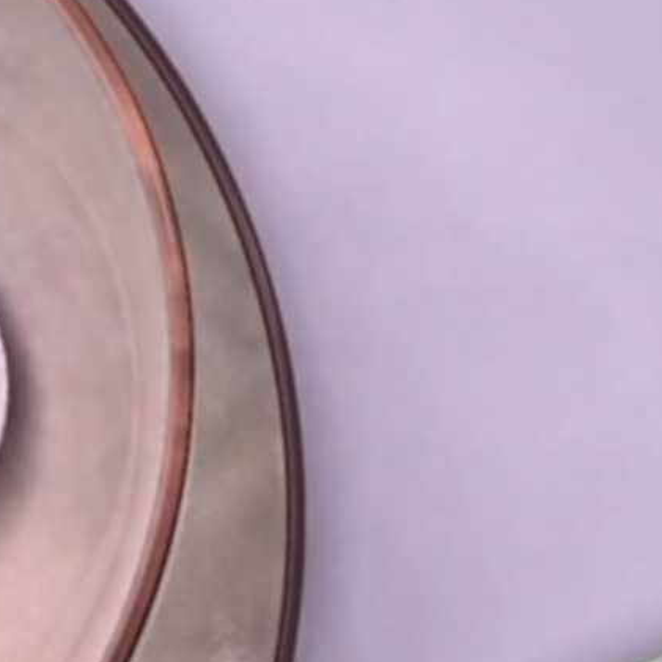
how much behind the spot at pixel (150, 236) is the spot at pixel (576, 617)
No need to be exact.

6 centimeters

How far is the spot at pixel (483, 348) from where the picture was taken? No need to be exact.

21 centimeters

What depth would a depth sensor at the camera report for the spot at pixel (434, 181)? No need to be exact.

22 centimeters

Estimate depth: the spot at pixel (434, 244). No need to be exact.

22 centimeters

I want to know how far the spot at pixel (167, 244) is from the camera. No need to be exact.

14 centimeters

